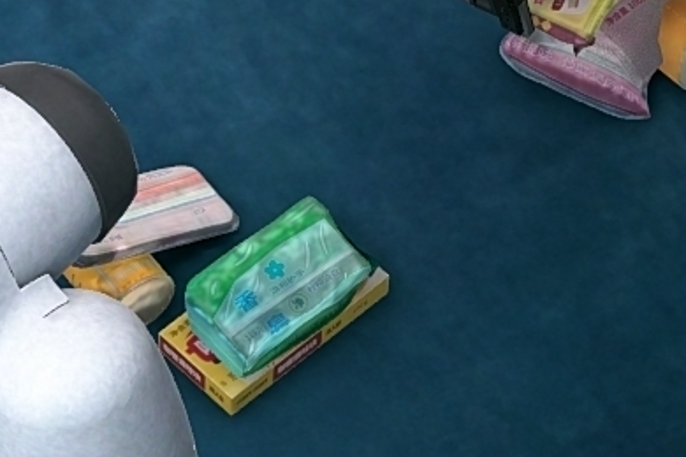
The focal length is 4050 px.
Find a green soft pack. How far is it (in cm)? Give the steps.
Location: (270, 306)
Opposite edges: (204, 343), (346, 236)
Size in pixels = √((346 − 204)² + (343 − 236)²) = 178 px
Physical size ≈ 12.4 cm
Depth = focal length × physical size / size in pixels = 4050 × 12.4 / 178 = 282.1 cm
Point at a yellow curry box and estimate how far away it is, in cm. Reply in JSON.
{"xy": [203, 362], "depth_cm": 278.0}
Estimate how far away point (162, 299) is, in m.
2.816
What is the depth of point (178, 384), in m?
2.798
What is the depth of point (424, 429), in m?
2.775
